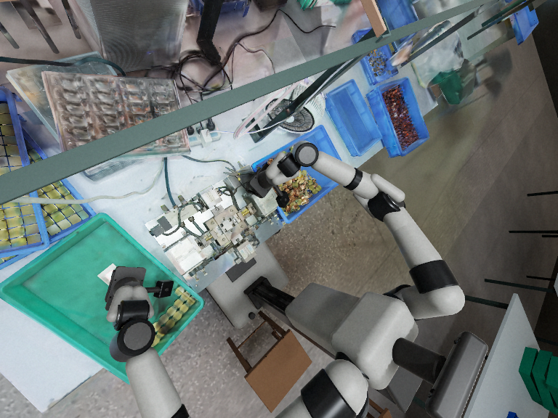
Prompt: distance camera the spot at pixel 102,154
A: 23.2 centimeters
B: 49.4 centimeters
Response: A: 23.2 centimeters

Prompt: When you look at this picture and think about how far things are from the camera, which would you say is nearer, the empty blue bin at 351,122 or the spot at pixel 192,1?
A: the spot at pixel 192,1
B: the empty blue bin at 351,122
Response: A: the spot at pixel 192,1

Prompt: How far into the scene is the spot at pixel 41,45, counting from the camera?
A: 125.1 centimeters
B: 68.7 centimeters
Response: B: 68.7 centimeters

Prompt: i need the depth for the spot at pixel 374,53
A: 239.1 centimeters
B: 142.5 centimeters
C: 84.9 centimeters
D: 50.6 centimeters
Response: B: 142.5 centimeters

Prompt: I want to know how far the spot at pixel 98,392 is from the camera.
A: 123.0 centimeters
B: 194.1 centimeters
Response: A: 123.0 centimeters

